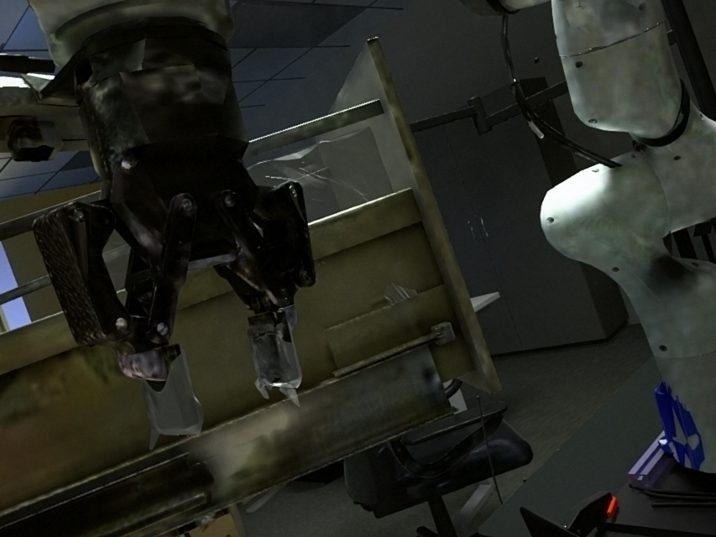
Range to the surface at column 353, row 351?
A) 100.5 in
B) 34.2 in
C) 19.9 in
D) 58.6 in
C
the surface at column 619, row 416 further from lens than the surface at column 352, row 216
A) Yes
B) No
A
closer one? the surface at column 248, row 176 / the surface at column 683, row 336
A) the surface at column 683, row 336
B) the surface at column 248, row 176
B
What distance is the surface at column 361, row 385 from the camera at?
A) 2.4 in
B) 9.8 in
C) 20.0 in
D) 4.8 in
C
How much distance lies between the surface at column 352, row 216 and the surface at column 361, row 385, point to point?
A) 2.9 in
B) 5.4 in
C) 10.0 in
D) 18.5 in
B
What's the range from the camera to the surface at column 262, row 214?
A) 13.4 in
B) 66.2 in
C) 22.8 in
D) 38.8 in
A
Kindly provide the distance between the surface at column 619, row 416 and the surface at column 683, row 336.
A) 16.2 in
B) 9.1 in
A
